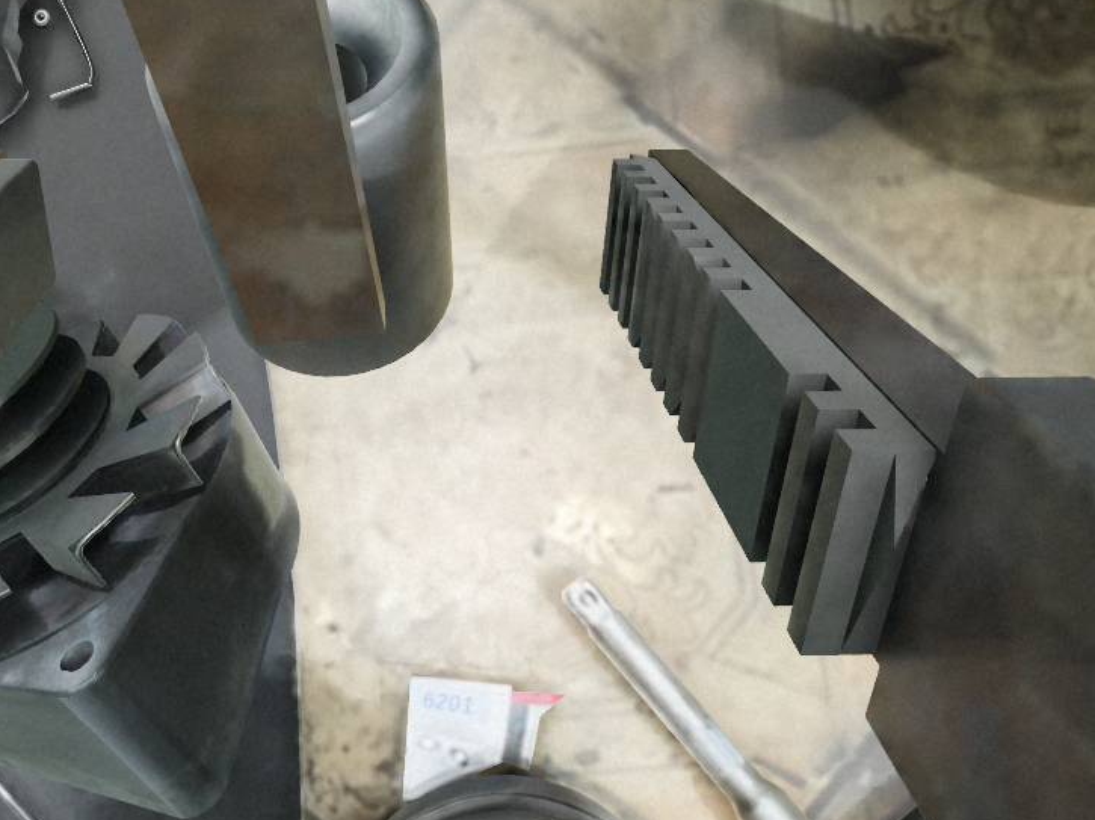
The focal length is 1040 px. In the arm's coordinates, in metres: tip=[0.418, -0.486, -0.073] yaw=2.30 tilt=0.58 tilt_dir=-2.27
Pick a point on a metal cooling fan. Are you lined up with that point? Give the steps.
Metal cooling fan: at (177, 385)
Where the gripper would land: (351, 260)
Gap right in the picture ≈ -0.074 m
Gap up in the picture ≈ 0.011 m (as if seen from straight overhead; perspective puts the point's pixel below the landing spot)
Picture right, in the arm's axes = (cos(yaw), sin(yaw)) = (cos(2.30), sin(2.30)) = (-0.666, 0.746)
Picture up, in the arm's axes = (-sin(yaw), cos(yaw)) = (-0.746, -0.666)
Move = gap right · picture right + gap up · picture up = -0.074 · (-0.666, 0.746) + 0.011 · (-0.746, -0.666) = (0.041, -0.063) m
Goal = tip + move = (0.418, -0.486) + (0.041, -0.063) = (0.459, -0.549) m
Distance to move = √(0.041² + (-0.063)²) = 0.075 m
Lined up (within 0.02 m)? 0.075 ≥ 0.02, so no
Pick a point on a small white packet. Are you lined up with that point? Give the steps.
Small white packet: at (503, 728)
Where the gripper would land: (351, 260)
Gap right in the picture ≈ 0.023 m
Gap up in the picture ≈ -0.109 m
Picture right, in the arm's axes = (cos(yaw), sin(yaw)) = (cos(2.30), sin(2.30)) = (-0.666, 0.746)
Picture up, in the arm's axes = (-sin(yaw), cos(yaw)) = (-0.746, -0.666)
Move = gap right · picture right + gap up · picture up = 0.023 · (-0.666, 0.746) + (-0.109) · (-0.746, -0.666) = (0.066, 0.090) m
Goal = tip + move = (0.418, -0.486) + (0.066, 0.090) = (0.484, -0.396) m
Distance to move = √(0.066² + 0.090²) = 0.112 m
Lined up (within 0.02 m)? 0.112 ≥ 0.02, so no
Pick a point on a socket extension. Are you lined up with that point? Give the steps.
Socket extension: at (678, 710)
Where the gripper would land: (351, 260)
Gap right in the picture ≈ 0.088 m
Gap up in the picture ≈ -0.101 m
Picture right, in the arm's axes = (cos(yaw), sin(yaw)) = (cos(2.30), sin(2.30)) = (-0.666, 0.746)
Picture up, in the arm's axes = (-sin(yaw), cos(yaw)) = (-0.746, -0.666)
Move = gap right · picture right + gap up · picture up = 0.088 · (-0.666, 0.746) + (-0.101) · (-0.746, -0.666) = (0.017, 0.133) m
Goal = tip + move = (0.418, -0.486) + (0.017, 0.133) = (0.435, -0.353) m
Distance to move = √(0.017² + 0.133²) = 0.134 m
Lined up (within 0.02 m)? 0.134 ≥ 0.02, so no
